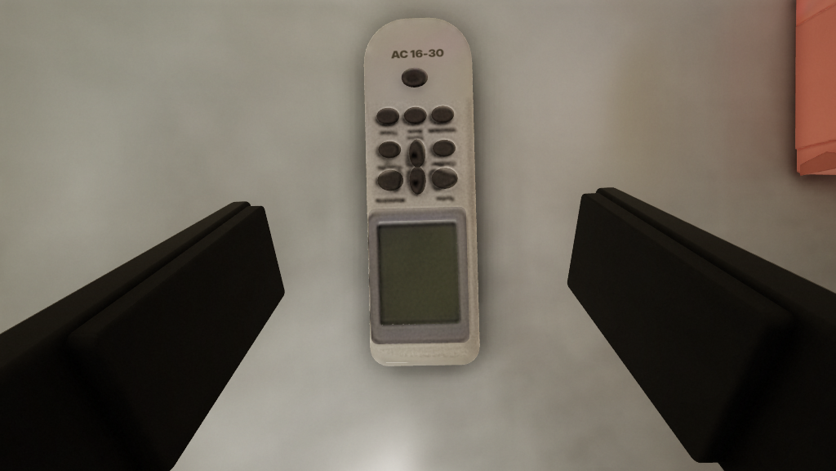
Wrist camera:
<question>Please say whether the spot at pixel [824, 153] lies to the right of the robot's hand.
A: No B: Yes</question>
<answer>B</answer>
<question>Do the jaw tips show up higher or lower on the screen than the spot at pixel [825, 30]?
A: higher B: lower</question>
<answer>B</answer>
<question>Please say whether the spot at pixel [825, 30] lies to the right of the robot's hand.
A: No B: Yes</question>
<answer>B</answer>
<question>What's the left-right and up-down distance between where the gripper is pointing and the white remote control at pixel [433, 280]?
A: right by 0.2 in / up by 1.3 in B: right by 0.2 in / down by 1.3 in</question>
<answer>B</answer>
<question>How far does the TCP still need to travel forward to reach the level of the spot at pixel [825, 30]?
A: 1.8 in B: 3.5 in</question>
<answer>B</answer>
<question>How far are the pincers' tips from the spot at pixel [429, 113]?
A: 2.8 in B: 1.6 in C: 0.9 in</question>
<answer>A</answer>
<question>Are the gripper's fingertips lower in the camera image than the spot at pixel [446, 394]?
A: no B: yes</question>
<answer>A</answer>
